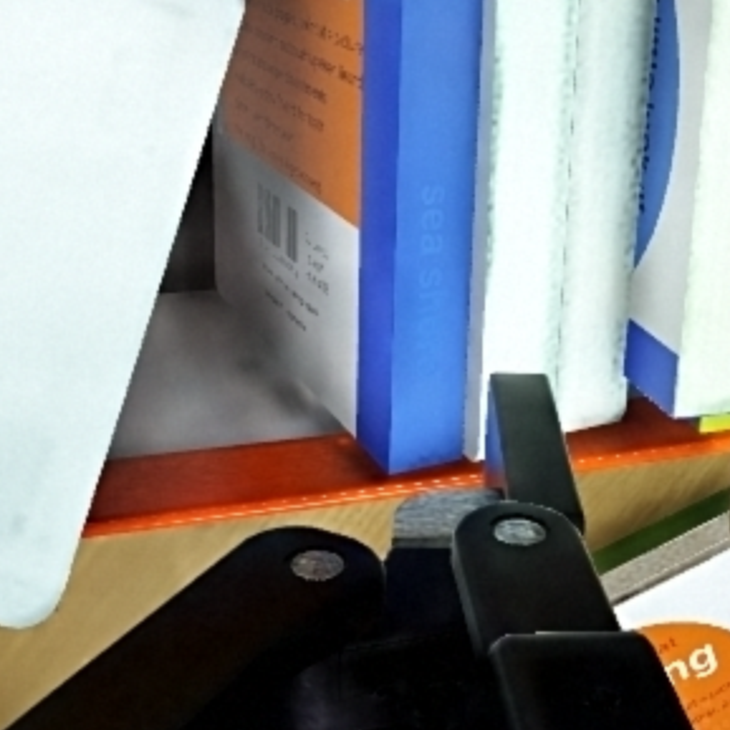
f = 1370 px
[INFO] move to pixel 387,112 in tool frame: left by 3.2 cm / up by 3.3 cm / forward by 4.0 cm
